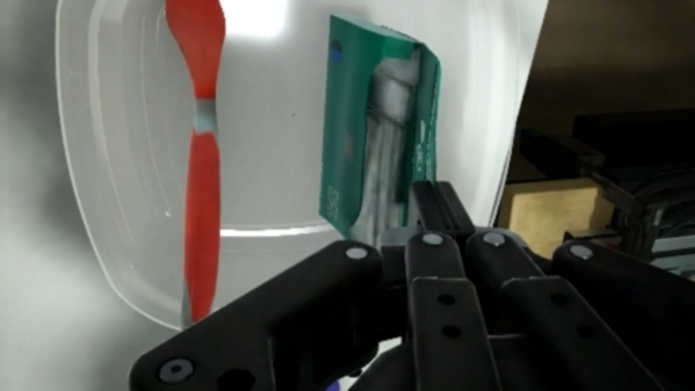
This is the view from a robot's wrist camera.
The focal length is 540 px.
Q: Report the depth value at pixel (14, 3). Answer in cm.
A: approx. 21.2cm
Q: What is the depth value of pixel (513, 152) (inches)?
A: approx. 53.8in
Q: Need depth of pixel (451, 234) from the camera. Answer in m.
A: approx. 0.134m
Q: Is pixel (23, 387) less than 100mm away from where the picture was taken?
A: no
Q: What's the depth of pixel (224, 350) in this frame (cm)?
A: approx. 8.9cm
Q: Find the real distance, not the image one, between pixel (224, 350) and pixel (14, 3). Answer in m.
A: approx. 0.193m
